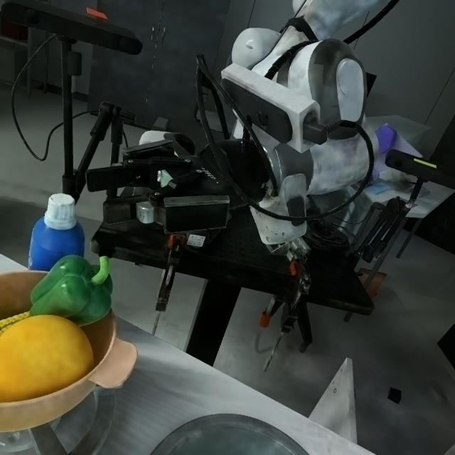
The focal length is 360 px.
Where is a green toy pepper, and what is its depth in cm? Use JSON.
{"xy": [93, 284], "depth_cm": 26.1}
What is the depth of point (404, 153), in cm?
77.9
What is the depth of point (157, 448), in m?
0.280
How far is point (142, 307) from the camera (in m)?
1.655
